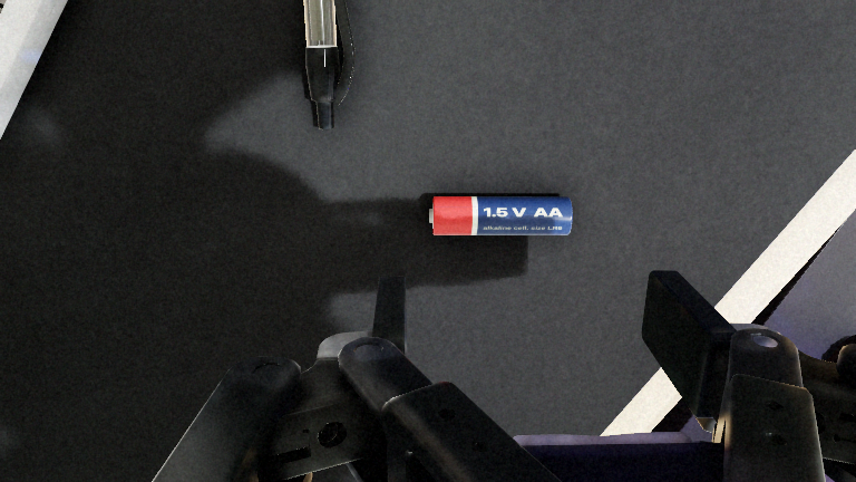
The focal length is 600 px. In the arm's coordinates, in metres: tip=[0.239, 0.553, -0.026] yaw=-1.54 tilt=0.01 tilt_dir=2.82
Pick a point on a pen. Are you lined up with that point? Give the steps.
Pen: at (320, 66)
Where the gripper would land: (501, 232)
Offset right in the picture ~ -0.061 m
Offset up in the picture ~ 0.057 m
Picture right, in the arm's axes = (cos(yaw), sin(yaw)) = (cos(-1.54), sin(-1.54)) = (0.031, -1.000)
Picture up, in the arm's axes = (-sin(yaw), cos(yaw)) = (1.000, 0.031)
Move = offset right * picture right + offset up * picture up = -0.061 * (0.031, -1.000) + 0.057 * (1.000, 0.031) = (0.055, 0.063) m
New position = tip + move = (0.239, 0.553) + (0.055, 0.063) = (0.294, 0.616) m
Distance to move = sqrt(0.055**2 + 0.063**2) = 0.084 m
Lined up (within 0.02 m)? 0.084 >= 0.02, so no
